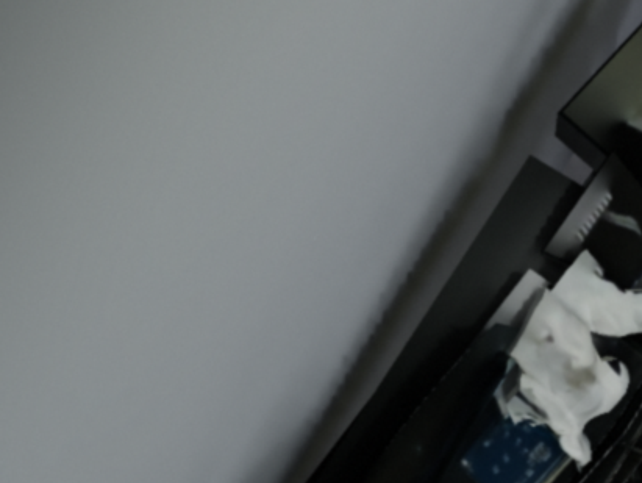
In camera coordinates, the white rag located at (564, 388) has a depth of 4.3 metres.
From the viewpoint of this photo, the black slotted panel located at (619, 249) is 4.4 metres away.
The spot at pixel (410, 468) appears at a camera distance of 4.3 metres.
The distance between the camera and the spot at pixel (505, 368) comes out to 4.3 metres.
Along the camera's viewing axis, the spot at pixel (461, 475) is 4.3 metres out.
The camera is separated from the spot at pixel (625, 397) by 4.4 metres.
The distance from the spot at pixel (580, 260) to the spot at pixel (505, 368) is 0.1 metres.
